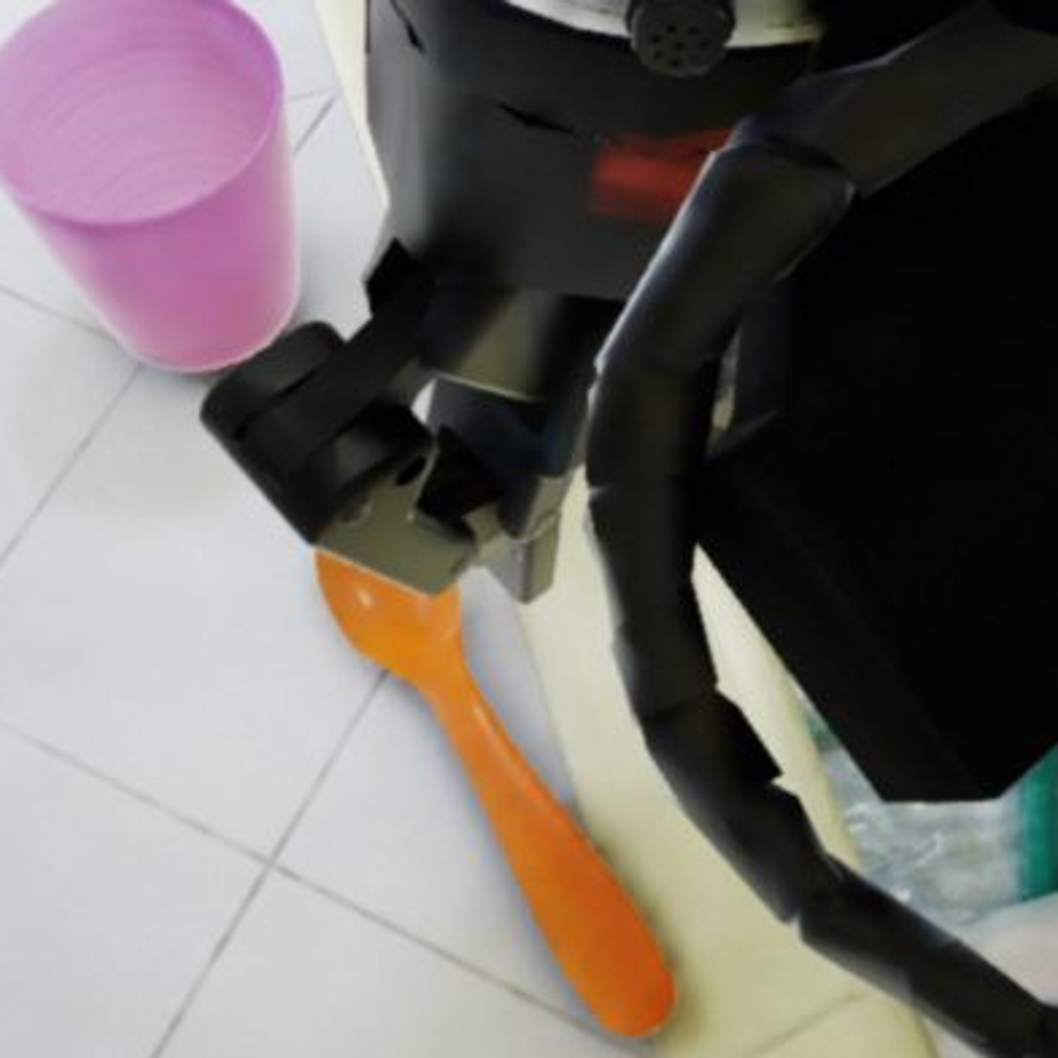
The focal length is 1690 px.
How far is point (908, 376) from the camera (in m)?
0.142
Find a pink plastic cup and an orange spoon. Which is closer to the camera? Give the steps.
Pink plastic cup: at (201, 128), depth ≈ 46.9 cm
Orange spoon: at (562, 894), depth ≈ 40.1 cm
Comparison: 40.1 < 46.9
Answer: orange spoon
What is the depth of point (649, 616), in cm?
14.6
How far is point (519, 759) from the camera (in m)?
0.414
